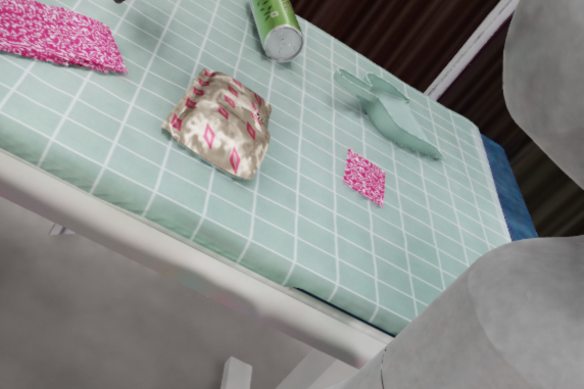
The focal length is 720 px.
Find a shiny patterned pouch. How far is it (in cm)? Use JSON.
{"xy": [222, 141], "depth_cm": 69.3}
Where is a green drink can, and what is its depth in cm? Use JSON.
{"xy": [278, 12], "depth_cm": 94.3}
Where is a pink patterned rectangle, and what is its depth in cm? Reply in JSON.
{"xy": [86, 31], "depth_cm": 73.5}
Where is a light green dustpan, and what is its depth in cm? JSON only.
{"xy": [399, 132], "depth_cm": 96.2}
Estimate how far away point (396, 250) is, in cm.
77.4
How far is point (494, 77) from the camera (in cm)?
137.7
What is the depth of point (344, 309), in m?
0.669
